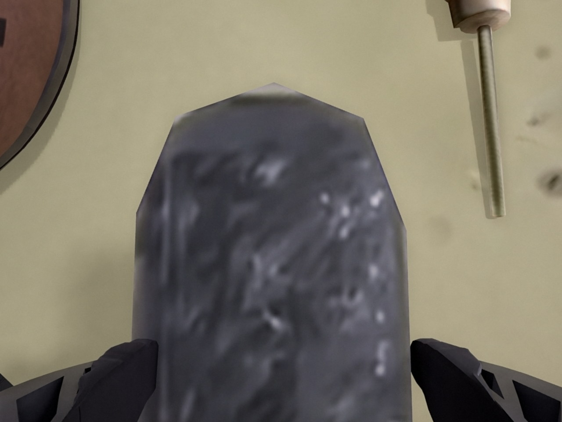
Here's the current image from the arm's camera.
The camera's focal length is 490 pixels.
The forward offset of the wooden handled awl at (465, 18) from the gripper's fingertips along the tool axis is 5.5 cm.
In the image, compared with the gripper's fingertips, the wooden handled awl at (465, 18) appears higher.
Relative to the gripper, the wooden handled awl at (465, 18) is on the right.
